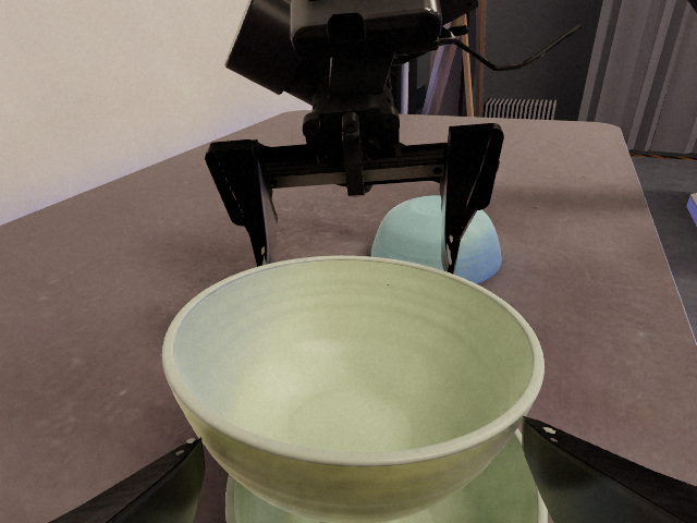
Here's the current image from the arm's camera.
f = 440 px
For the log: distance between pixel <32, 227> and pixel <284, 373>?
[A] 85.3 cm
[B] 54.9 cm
B
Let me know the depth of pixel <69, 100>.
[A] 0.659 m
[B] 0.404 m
A
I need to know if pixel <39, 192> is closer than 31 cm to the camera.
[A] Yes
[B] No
B
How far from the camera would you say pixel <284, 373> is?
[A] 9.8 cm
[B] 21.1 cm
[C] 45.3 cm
B
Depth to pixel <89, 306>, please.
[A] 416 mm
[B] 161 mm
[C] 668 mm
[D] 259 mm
A
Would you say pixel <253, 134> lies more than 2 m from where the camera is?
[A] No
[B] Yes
A
